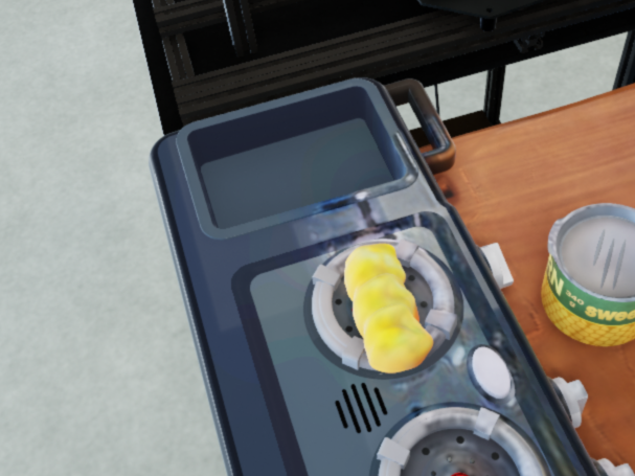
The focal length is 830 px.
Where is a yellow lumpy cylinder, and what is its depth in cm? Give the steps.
Location: (378, 279)
Edge pixels: (364, 246), (407, 370)
Span in pixels = sqrt((407 - 364)^2 + (370 - 246)^2) = 131 px
Physical span: about 7.5 cm
Depth = focal length * physical span / span in pixels = 830 * 7.5 / 131 = 47.5 cm
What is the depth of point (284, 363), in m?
0.472
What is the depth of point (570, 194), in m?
0.571
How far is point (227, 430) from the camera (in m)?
0.449
